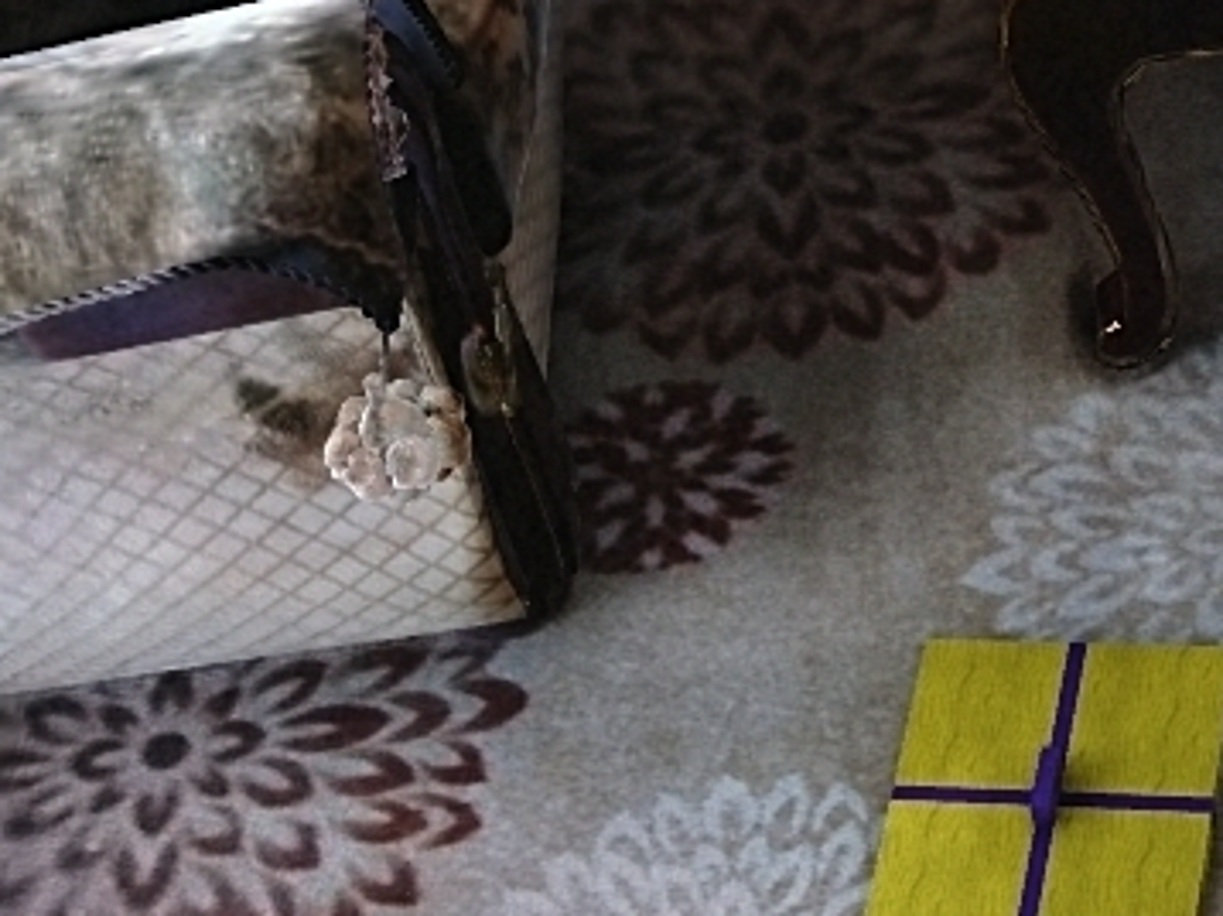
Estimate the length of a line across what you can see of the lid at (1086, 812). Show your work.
Physical size ~ 23.8 cm
Opposite edges: (892, 800), (1216, 820)
Size in the image = sqrt((1216 - 892)**2 + (820 - 800)**2) = 325 px
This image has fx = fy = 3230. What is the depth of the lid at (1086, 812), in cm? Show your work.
Depth = focal length * physical size / size in the image = 3230 * 23.8 / 325 = 236.5 cm
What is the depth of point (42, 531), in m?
2.51
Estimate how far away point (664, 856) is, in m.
2.45
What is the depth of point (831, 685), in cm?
251.5
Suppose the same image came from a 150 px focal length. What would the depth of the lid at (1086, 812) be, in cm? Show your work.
Depth = focal length * physical size / size in the image = 150 * 23.8 / 325 = 11.0 cm
